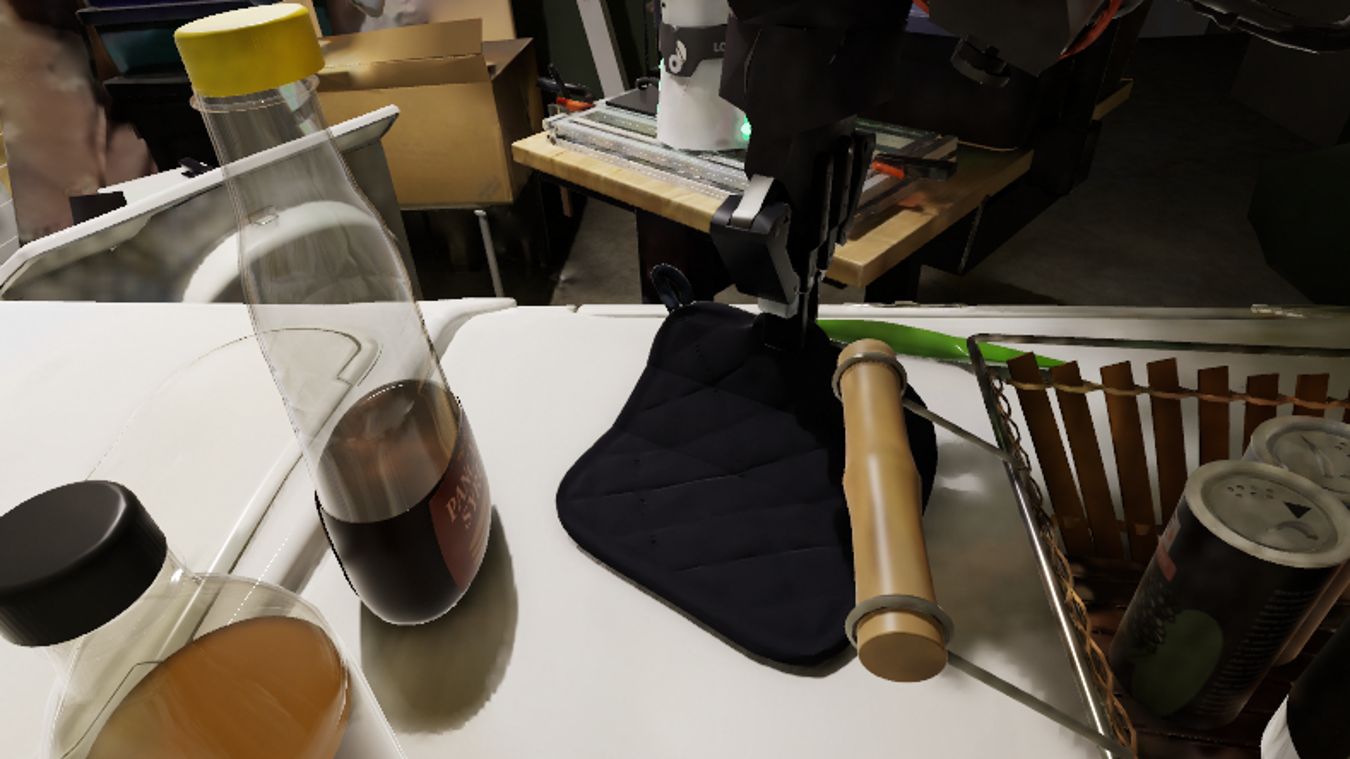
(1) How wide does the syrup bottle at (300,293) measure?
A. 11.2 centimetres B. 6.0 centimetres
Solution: B
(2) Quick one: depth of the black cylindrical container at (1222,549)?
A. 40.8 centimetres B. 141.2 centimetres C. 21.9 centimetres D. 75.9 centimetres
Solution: C
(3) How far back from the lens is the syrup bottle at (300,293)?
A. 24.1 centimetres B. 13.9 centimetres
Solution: A
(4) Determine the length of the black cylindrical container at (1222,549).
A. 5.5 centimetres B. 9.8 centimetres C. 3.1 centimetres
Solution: B
